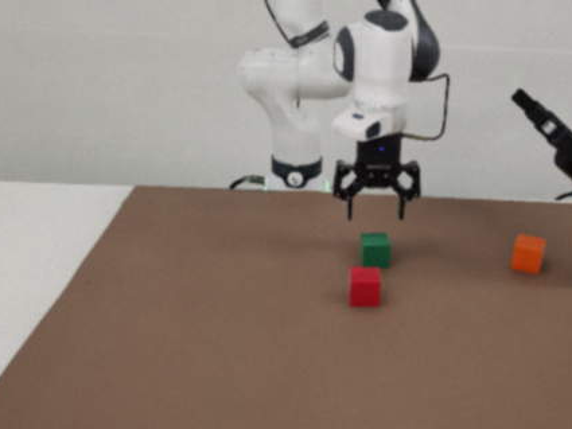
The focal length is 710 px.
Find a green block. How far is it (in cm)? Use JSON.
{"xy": [377, 256], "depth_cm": 125.5}
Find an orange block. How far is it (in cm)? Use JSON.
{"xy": [526, 257], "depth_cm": 126.8}
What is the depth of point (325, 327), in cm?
109.9
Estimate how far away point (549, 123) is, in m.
1.024
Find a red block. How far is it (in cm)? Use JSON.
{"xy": [365, 280], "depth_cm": 113.4}
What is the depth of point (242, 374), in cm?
98.8
